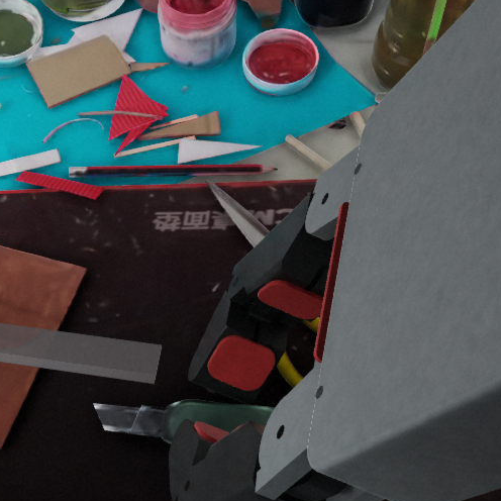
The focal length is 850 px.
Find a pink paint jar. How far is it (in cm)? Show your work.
Position in the image: (204, 35)
Endpoints: (157, 16), (236, 16)
Size in the image = 236 - 157 = 79 px
Physical size: about 6.0 cm
Depth = focal length * physical size / size in the image = 850 * 6.0 / 79 = 64.6 cm
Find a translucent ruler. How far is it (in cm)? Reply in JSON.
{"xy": [64, 355], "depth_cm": 54.2}
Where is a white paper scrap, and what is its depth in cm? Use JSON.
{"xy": [123, 32], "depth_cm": 69.3}
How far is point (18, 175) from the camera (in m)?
0.635
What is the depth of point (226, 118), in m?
0.647
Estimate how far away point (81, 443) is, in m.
0.518
